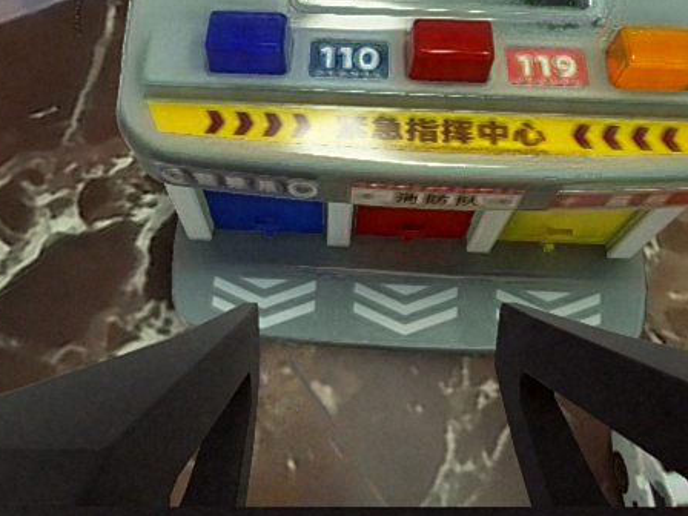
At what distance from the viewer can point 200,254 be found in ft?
1.05

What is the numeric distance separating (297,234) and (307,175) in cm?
10.9

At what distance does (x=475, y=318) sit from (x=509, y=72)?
0.452 feet

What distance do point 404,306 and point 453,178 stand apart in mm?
113

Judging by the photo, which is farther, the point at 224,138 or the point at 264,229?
the point at 264,229

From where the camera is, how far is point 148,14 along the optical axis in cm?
22.1

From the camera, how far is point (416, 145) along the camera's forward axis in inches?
8.55

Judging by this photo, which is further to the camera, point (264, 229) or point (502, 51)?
point (264, 229)

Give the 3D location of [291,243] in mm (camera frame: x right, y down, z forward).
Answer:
(-27, -8, 323)

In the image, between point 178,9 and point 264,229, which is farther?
point 264,229

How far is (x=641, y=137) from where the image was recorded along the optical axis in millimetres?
220

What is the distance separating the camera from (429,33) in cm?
20.6

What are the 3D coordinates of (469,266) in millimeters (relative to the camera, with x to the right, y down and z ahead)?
(62, 3, 322)

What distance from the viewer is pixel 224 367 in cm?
8.6

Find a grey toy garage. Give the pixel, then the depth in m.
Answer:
[489, 9], 0.224 m

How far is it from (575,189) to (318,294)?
0.459ft

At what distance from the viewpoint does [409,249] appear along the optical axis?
32.4cm

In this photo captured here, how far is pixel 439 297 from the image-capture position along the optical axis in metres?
0.32
